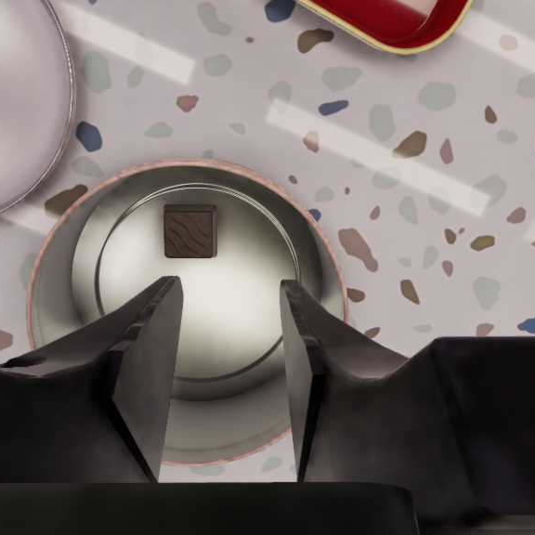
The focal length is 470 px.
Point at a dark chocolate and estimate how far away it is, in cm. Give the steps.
Location: (201, 231)
Edges: (163, 231), (217, 231)
Span in the image = 217 - 163 = 54 px
True span ~ 2.7 cm
Distance = focal length * true span / span in the image = 470 * 2.7 / 54 = 23.5 cm
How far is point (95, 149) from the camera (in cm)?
24.2
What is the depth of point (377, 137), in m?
0.246
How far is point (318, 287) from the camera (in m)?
0.257
